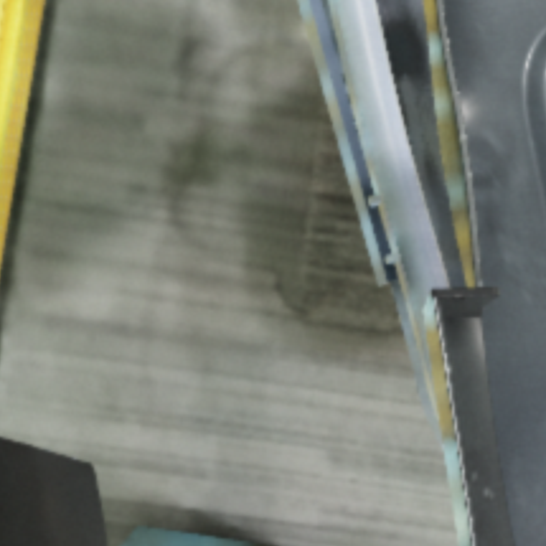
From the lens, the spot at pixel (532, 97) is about 269 millimeters away.
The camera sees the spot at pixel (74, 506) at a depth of 102 millimeters.
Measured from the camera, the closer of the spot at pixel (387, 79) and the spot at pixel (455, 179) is the spot at pixel (455, 179).
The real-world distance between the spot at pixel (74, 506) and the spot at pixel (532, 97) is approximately 201 millimeters.
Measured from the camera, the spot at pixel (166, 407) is 1031 millimeters away.
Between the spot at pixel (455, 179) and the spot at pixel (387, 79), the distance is 252 millimeters.
